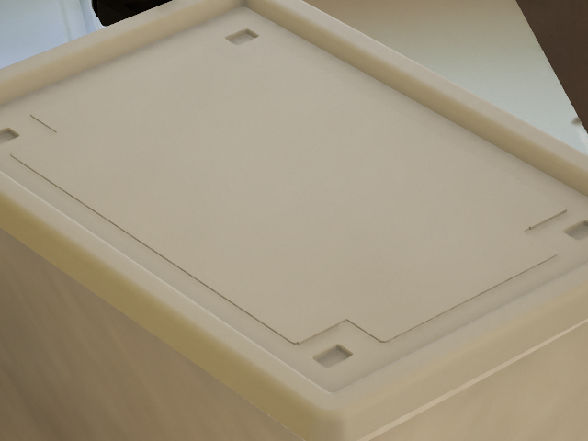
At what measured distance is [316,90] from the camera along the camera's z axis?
1.91 m

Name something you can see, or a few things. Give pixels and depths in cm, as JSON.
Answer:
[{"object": "lidded container", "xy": [164, 181], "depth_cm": 181.8}]

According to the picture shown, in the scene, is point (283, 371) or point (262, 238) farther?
point (262, 238)

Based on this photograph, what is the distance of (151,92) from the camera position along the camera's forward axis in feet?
6.28

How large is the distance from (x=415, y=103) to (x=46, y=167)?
0.26m

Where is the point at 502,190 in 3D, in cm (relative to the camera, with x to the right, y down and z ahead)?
(13.3, -1.9, 180.2)

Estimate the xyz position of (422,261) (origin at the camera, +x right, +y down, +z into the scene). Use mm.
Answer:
(79, 25, 1734)

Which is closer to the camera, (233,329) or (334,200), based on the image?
(233,329)

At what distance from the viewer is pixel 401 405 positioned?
5.293 ft

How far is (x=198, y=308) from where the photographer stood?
167.5 centimetres

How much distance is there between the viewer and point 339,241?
175.5cm

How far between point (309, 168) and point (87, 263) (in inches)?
7.09

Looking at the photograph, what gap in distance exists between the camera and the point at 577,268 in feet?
5.60

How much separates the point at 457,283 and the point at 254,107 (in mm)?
250

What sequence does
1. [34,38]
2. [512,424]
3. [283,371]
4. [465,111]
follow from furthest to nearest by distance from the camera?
[34,38], [465,111], [512,424], [283,371]

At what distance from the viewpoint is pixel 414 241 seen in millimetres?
1754

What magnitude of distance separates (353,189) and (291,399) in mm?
241

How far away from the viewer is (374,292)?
5.598 ft
